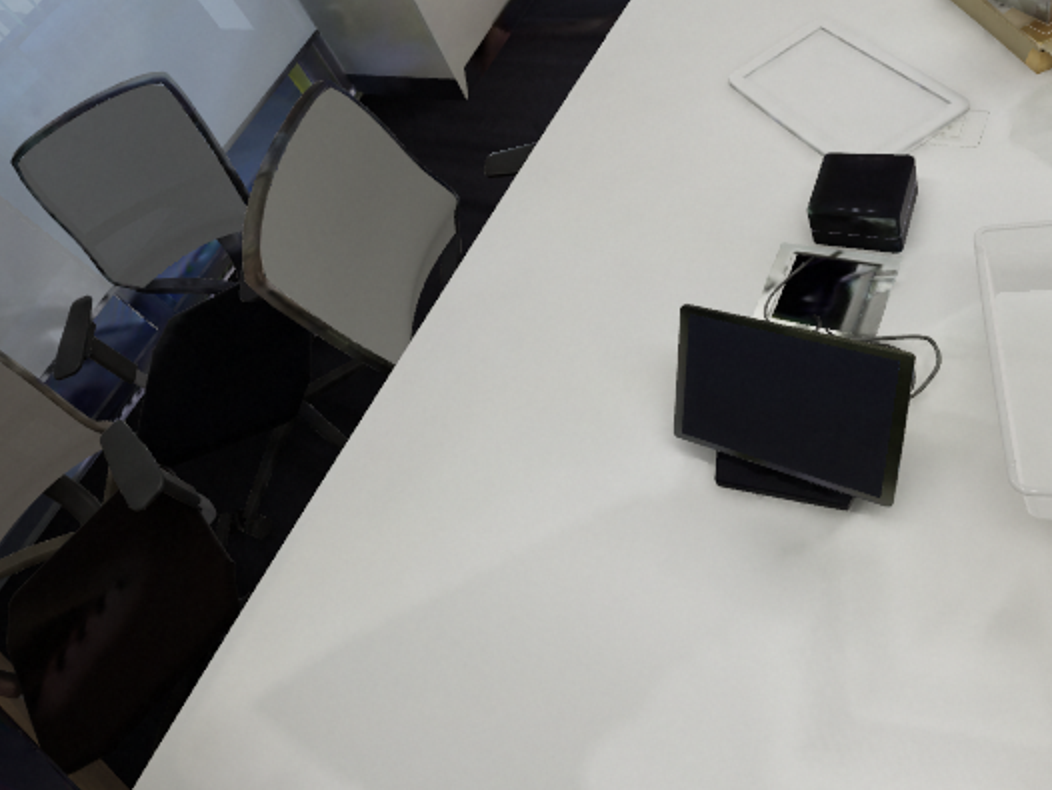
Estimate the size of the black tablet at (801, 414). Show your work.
Actual size ≈ 25.2 cm
Opposite edges: (676, 390), (903, 434)
Apparent size = √((903 − 676)² + (434 − 390)²) = 231 px
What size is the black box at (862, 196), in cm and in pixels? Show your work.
Actual size ≈ 13.5 cm
Opposite edges: (856, 249), (867, 154)
Apparent size = √((867 − 856)² + (249 − 154)²) = 96 px
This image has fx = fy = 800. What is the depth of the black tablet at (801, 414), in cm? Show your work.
Depth = focal length × actual size / apparent size = 800 × 25.2 / 231 = 87.3 cm
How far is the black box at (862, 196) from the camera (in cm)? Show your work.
Depth = focal length × actual size / apparent size = 800 × 13.5 / 96 = 112.5 cm
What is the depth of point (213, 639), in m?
1.549
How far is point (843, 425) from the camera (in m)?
0.884
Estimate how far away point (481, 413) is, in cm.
123.2
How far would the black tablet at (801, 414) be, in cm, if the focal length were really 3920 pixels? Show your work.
Depth = focal length × actual size / apparent size = 3920 × 25.2 / 231 = 427.6 cm
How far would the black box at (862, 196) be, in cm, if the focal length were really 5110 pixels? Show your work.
Depth = focal length × actual size / apparent size = 5110 × 13.5 / 96 = 718.6 cm
